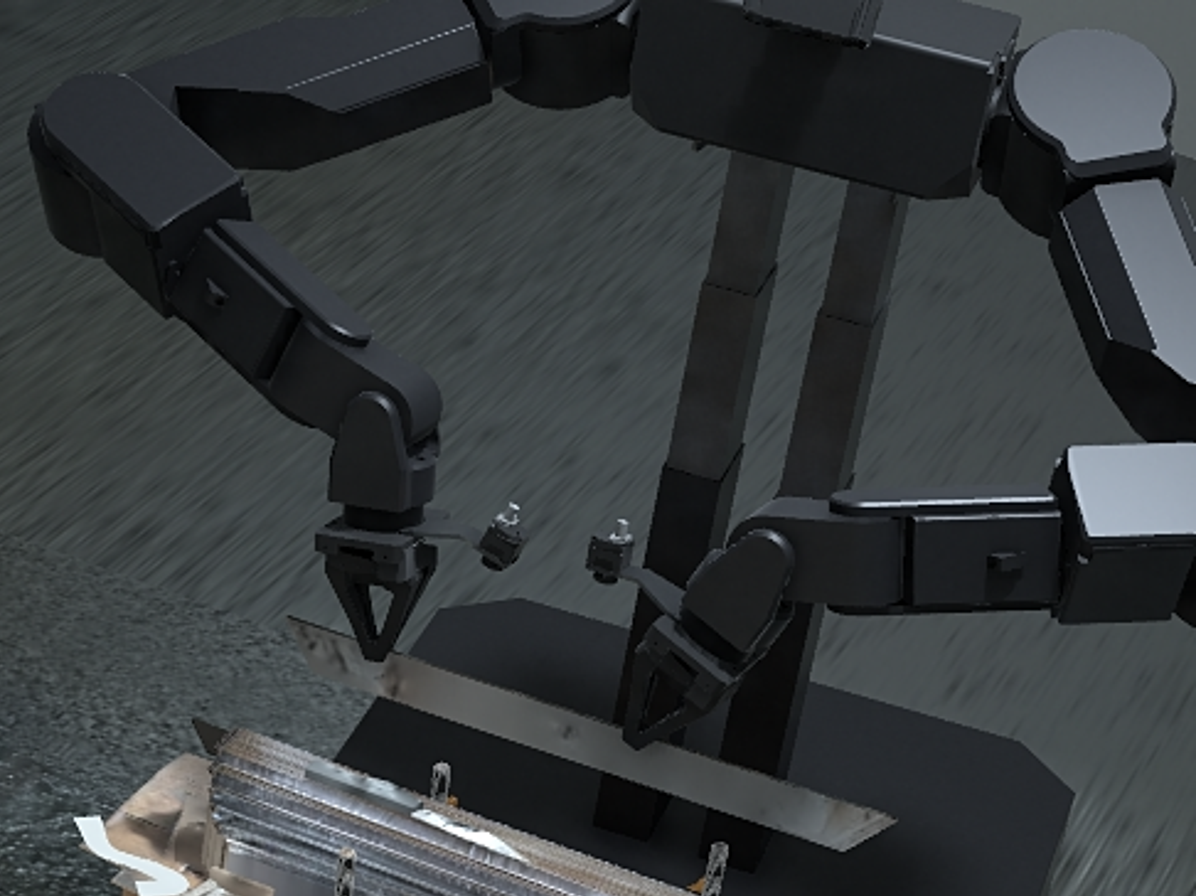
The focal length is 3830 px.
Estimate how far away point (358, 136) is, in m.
2.809
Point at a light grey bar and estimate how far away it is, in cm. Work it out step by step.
Location: (823, 818)
Edge pixels: (298, 645), (870, 836)
Apparent size = √((870 - 298)² + (836 - 645)²) = 603 px
True size ≈ 43.0 cm
Distance = focal length · true size / apparent size = 3830 · 43.0 / 603 = 273.1 cm
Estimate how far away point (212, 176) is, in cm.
270.0
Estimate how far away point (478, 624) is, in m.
3.530
